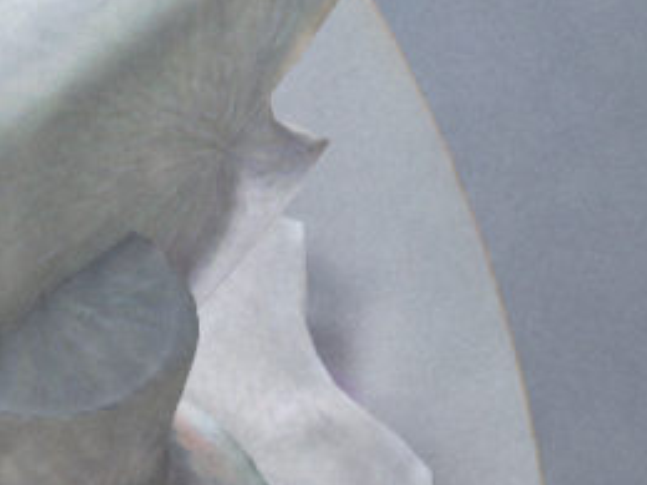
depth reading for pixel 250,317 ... 64.5 cm.
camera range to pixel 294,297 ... 65.1 cm.
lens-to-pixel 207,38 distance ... 42.7 cm.
